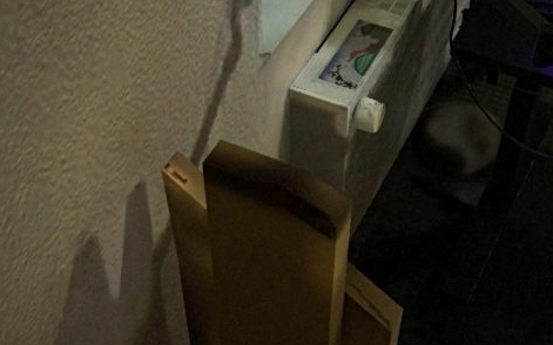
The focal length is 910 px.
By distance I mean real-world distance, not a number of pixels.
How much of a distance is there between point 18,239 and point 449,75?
1.812 meters

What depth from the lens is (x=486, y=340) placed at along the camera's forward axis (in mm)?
2039

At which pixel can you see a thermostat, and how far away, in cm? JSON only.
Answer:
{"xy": [370, 108], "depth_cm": 168.0}

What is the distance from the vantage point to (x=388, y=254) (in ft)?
7.229

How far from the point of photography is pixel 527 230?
224.9 cm

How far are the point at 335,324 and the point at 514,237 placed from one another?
1.134 meters

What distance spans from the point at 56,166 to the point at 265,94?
608 millimetres

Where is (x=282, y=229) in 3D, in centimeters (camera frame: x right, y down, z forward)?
(0.7, 6.9, 109.4)

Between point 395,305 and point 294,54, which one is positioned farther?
point 294,54

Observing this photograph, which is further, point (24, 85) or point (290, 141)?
point (290, 141)

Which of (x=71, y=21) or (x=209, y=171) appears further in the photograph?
(x=209, y=171)

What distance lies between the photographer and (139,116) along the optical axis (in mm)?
1206

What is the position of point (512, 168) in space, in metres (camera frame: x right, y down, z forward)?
(0.542, -0.009, 2.072)

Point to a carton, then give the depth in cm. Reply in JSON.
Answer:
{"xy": [251, 221], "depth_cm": 111.3}

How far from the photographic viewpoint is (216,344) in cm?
149.7

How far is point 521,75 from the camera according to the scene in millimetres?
1549

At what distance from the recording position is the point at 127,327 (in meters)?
1.410

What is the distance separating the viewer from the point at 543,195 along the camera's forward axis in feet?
7.630

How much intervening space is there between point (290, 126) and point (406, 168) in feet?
2.307
